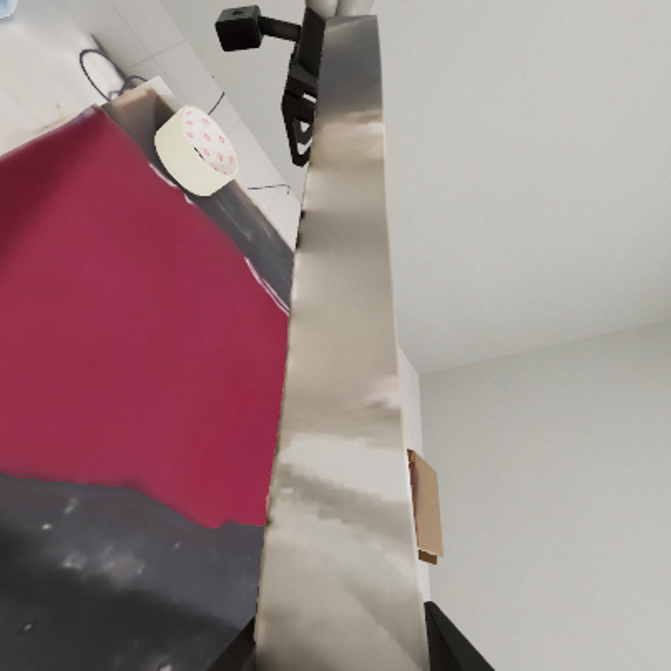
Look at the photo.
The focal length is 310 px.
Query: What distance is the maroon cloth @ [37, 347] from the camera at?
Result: 248 millimetres or so.
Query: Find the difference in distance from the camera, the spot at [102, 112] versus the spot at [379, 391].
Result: Just about 254 millimetres.
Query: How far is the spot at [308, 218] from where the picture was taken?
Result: The depth is 138 millimetres.
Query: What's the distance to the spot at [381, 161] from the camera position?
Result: 164 millimetres from the camera.
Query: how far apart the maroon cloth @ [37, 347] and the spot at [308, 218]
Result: Roughly 247 millimetres.
